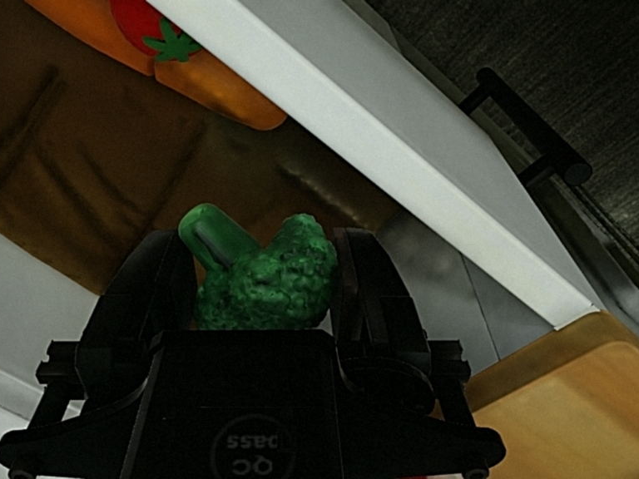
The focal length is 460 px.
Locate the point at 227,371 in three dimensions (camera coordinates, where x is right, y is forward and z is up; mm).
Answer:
(-14, 69, -20)

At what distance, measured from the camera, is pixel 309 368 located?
70mm

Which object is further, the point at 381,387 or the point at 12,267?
the point at 12,267

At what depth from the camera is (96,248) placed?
20.8 cm

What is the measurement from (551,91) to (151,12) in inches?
24.87

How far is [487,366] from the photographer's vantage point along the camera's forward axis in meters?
0.149

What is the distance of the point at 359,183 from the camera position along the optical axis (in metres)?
0.230

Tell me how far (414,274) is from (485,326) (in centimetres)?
5.4

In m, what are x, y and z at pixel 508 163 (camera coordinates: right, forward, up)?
(0.157, 0.401, 0.064)

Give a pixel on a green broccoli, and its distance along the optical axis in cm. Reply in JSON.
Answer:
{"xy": [284, 288], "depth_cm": 11.9}

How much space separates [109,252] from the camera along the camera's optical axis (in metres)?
0.211

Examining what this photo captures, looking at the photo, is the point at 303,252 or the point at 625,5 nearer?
the point at 303,252

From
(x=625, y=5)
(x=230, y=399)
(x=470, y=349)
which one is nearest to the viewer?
(x=230, y=399)

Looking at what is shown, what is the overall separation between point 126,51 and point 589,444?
0.668 feet

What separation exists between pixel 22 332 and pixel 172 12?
0.145 metres

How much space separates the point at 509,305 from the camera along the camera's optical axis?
0.157 m

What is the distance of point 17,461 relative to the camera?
8.7cm

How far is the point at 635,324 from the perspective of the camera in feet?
0.920
